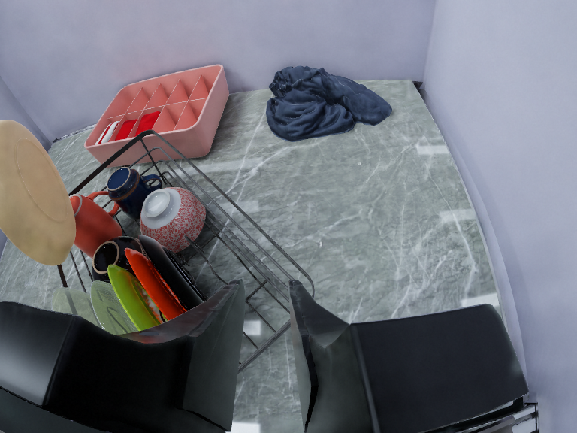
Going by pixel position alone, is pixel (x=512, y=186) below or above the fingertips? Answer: above
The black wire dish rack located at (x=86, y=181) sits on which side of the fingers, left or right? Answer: left
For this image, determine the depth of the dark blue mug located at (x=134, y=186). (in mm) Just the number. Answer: 415
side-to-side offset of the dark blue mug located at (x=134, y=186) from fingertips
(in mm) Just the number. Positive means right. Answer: -228
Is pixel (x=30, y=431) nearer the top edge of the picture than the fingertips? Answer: no
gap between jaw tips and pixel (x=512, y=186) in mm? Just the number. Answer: 429
